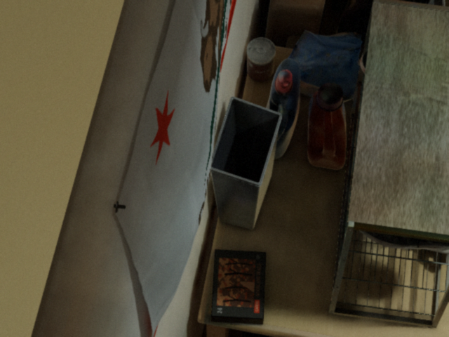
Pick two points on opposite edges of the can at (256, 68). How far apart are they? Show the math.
True size ~ 7.9 cm
Opposite edges: (247, 68), (273, 70)
Size in pixels = sqrt((273 - 247)**2 + (70 - 68)**2) = 26 px
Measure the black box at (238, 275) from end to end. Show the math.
True size ~ 20.1 cm
Opposite edges: (237, 322), (240, 250)
Size in pixels = sqrt((240 - 237)**2 + (322 - 250)**2) = 72 px
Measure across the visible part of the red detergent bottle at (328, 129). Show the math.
True size ~ 11.0 cm
Opposite edges: (308, 129), (345, 130)
Size in pixels = sqrt((345 - 308)**2 + (130 - 129)**2) = 37 px
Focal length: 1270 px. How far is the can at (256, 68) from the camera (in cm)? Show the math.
Distance from the camera = focal length * true size / size in pixels = 1270 * 7.9 / 26 = 385.9 cm
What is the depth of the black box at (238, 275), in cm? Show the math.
Distance from the camera = focal length * true size / size in pixels = 1270 * 20.1 / 72 = 354.5 cm
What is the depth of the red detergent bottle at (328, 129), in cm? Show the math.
Distance from the camera = focal length * true size / size in pixels = 1270 * 11.0 / 37 = 377.6 cm
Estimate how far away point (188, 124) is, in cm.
238.1
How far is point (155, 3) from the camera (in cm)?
200.2
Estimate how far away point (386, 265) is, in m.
3.563
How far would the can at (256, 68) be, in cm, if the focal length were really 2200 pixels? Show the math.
Distance from the camera = focal length * true size / size in pixels = 2200 * 7.9 / 26 = 668.5 cm
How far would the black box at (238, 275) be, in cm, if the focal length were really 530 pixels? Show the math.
Distance from the camera = focal length * true size / size in pixels = 530 * 20.1 / 72 = 148.0 cm
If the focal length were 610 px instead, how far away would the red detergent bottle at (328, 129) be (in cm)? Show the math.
Distance from the camera = focal length * true size / size in pixels = 610 * 11.0 / 37 = 181.4 cm
